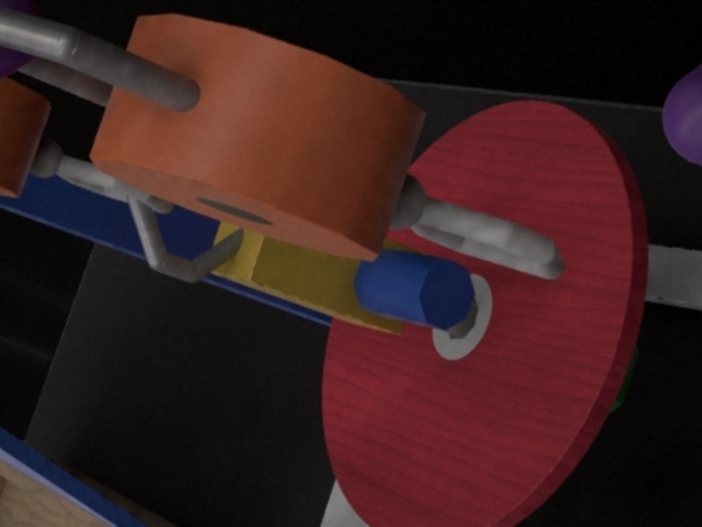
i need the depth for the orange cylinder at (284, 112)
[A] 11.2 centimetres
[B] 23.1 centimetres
B

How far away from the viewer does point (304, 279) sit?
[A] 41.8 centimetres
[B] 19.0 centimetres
A

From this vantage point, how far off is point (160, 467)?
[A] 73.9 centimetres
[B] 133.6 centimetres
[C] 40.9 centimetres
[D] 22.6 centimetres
A

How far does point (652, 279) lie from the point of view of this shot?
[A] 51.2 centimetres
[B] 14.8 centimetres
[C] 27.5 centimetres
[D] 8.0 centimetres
A

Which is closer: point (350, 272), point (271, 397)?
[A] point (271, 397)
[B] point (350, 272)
B

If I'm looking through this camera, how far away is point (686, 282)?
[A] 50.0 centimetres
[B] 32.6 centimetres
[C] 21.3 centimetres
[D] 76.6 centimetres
A

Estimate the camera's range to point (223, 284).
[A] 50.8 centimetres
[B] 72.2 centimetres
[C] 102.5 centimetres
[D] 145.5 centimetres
A

